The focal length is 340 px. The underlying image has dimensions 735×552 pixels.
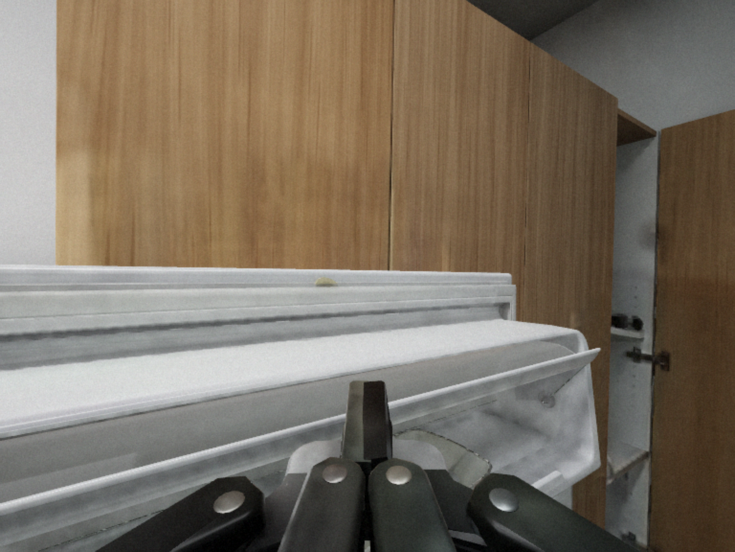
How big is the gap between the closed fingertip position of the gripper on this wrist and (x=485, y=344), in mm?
150

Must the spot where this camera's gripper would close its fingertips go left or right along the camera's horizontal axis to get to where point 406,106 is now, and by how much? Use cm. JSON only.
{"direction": "right", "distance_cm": 6.0}

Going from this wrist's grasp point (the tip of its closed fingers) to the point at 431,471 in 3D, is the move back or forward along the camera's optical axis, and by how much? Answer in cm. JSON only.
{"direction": "back", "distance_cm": 3.8}

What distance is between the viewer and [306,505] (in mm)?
60

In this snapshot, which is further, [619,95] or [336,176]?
[619,95]

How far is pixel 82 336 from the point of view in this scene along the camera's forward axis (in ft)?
0.626

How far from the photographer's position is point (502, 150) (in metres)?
0.655

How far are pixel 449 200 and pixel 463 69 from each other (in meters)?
0.231

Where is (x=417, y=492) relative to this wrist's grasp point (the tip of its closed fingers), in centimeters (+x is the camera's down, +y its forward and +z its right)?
(-0.4, -5.0, 0.9)

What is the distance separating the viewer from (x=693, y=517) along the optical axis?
3.364 ft

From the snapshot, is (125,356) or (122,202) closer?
(125,356)

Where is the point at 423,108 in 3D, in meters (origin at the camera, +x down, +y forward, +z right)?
(-0.266, 0.545, 0.089)

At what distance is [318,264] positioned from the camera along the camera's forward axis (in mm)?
454

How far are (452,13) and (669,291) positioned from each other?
1069 mm

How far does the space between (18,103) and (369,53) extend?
0.786 m

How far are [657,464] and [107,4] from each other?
165.5cm

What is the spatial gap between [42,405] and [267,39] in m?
0.439

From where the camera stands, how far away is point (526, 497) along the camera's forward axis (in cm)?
6.1

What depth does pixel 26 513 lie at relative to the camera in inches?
3.78

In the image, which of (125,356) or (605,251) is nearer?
(125,356)

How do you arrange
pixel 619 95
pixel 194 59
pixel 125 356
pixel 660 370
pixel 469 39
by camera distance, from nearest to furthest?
1. pixel 125 356
2. pixel 194 59
3. pixel 469 39
4. pixel 660 370
5. pixel 619 95

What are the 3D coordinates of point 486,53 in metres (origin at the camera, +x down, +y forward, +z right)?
(-0.405, 0.623, 0.217)

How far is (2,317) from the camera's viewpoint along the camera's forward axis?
16.4 centimetres

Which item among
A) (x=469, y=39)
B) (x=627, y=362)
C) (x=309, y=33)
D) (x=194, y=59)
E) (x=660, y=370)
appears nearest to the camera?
(x=194, y=59)

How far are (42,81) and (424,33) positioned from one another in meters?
0.828

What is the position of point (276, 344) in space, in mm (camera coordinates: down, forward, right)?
(47, 235, -63)

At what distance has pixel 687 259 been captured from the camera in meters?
1.040
